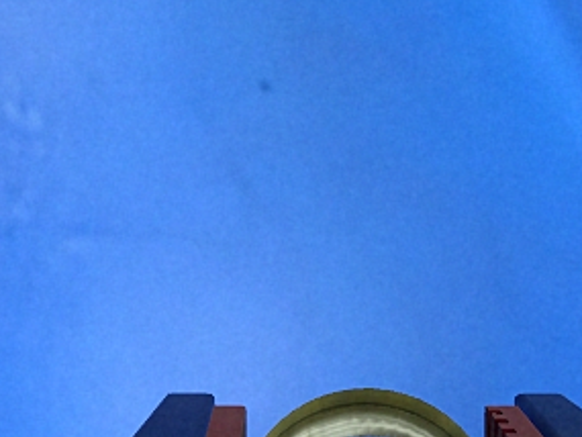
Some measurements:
A string stretched from pixel (x=43, y=315) to pixel (x=13, y=374) would measure 1.0 centimeters.
The estimated depth of pixel (x=43, y=315) from the camera is 21.0 centimeters.
The scene depth at pixel (x=1, y=233) is 21.7 centimeters.
The distance of pixel (x=456, y=303) from pixel (x=1, y=233) is about 7.0 centimeters.
The real-world distance between pixel (x=164, y=137) and pixel (x=395, y=33) is approximately 4.1 centimeters.
From the lens, pixel (x=456, y=303) is about 21.0 centimeters away.
